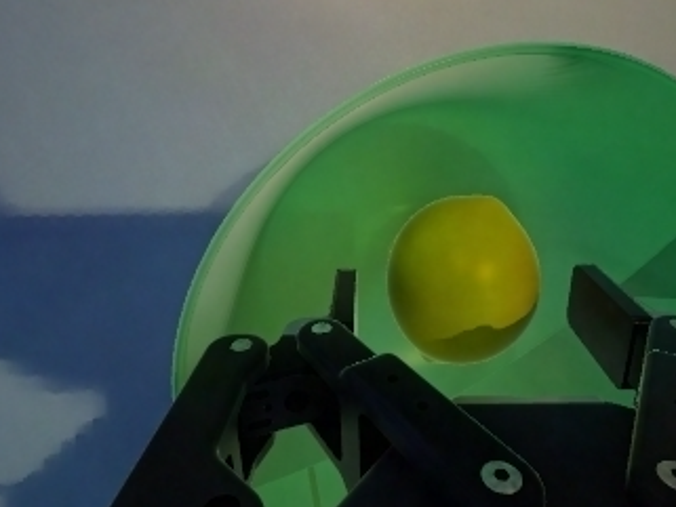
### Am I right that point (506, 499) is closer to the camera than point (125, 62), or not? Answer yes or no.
yes

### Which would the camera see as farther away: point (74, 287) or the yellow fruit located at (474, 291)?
Probably point (74, 287).

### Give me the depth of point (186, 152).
About 16.6 cm from the camera.

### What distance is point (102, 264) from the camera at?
Looks like 17.5 cm.

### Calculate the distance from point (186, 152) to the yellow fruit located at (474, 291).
Close to 10.6 cm.

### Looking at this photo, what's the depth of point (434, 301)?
About 15.0 cm from the camera.

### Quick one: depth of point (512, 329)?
Somewhere near 15.3 cm.

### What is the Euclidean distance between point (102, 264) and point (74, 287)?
Just about 1.3 cm.

